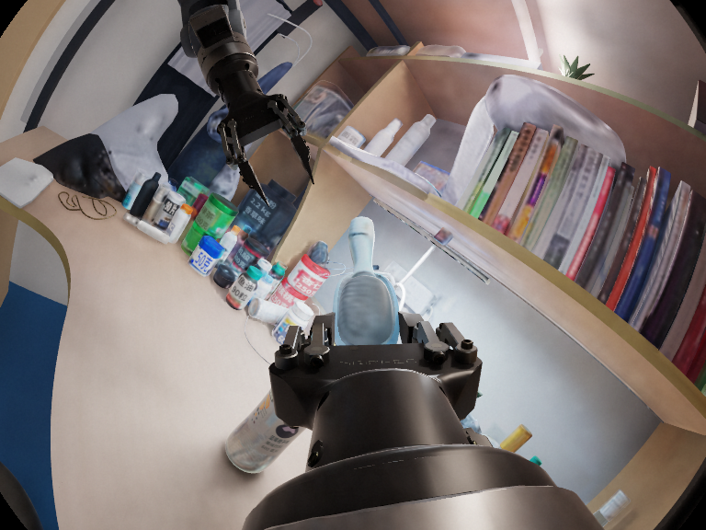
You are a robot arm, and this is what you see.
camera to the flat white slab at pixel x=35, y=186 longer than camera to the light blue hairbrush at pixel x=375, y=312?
Yes.
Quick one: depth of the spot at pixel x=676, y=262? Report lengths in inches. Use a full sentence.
The distance between the camera and the spot at pixel x=676, y=262 comes out to 7.9 in.
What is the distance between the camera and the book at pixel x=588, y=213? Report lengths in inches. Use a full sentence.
The camera sees the book at pixel x=588, y=213 at a depth of 13.4 in.
